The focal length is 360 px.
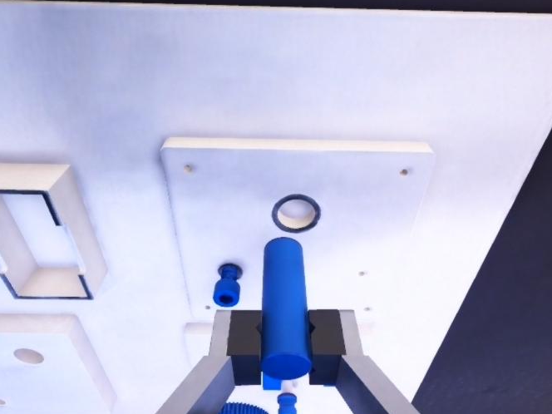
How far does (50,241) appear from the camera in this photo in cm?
18.6

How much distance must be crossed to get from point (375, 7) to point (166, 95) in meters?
0.08

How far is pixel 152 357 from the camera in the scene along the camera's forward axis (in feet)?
0.82

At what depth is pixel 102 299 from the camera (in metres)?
0.21

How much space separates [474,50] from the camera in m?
0.13

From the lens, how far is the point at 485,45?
0.13 m

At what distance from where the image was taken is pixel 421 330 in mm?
232

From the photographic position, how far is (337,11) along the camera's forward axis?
0.12 m

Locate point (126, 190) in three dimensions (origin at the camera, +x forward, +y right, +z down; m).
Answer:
(0.168, -0.069, -0.007)

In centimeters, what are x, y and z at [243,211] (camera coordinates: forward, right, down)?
(16.4, -1.5, 0.2)

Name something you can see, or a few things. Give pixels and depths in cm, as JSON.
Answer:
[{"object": "small blue fastener", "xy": [224, 296], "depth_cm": 17.7}, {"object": "blue peg", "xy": [288, 268], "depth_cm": 12.8}]

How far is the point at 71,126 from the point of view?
0.15 meters

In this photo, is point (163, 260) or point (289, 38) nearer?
point (289, 38)

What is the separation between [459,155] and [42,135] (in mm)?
176

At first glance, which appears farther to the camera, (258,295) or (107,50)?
(258,295)

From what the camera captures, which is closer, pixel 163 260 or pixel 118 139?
pixel 118 139

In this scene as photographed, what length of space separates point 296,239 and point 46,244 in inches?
5.06

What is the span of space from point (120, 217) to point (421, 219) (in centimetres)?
14.7
